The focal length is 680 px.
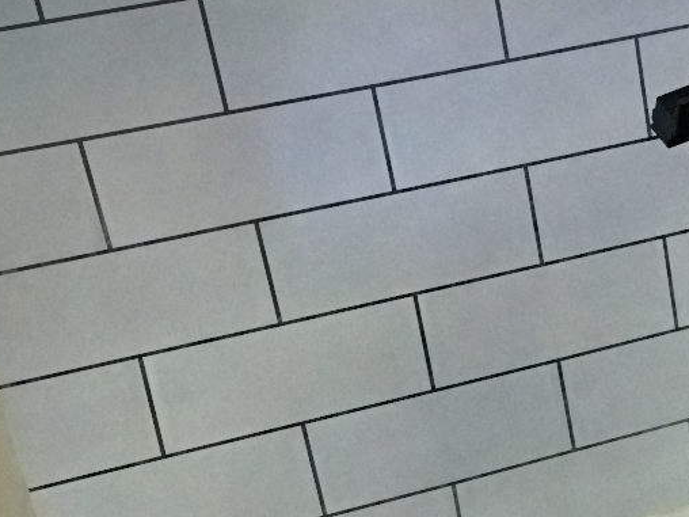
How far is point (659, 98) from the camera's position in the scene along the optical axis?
0.523 feet

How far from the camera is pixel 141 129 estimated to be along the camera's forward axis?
23.2 centimetres

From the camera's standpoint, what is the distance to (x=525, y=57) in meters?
0.240

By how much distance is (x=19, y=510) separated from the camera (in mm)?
230

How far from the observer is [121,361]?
0.238 m
